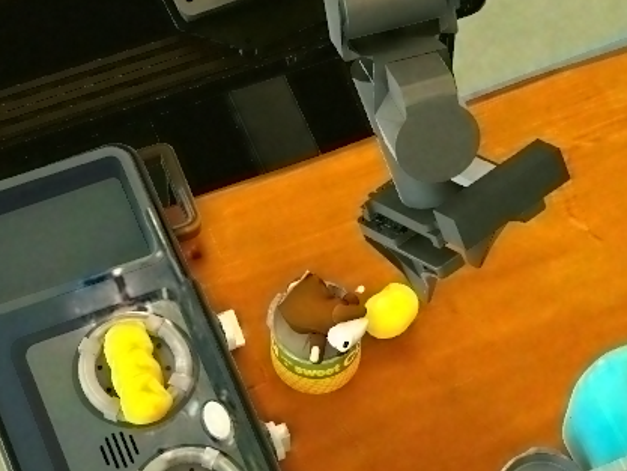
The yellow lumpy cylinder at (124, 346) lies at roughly 2.05 m from the camera.
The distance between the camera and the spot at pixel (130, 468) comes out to 2.04 m.
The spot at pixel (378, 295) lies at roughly 2.11 m from the camera.
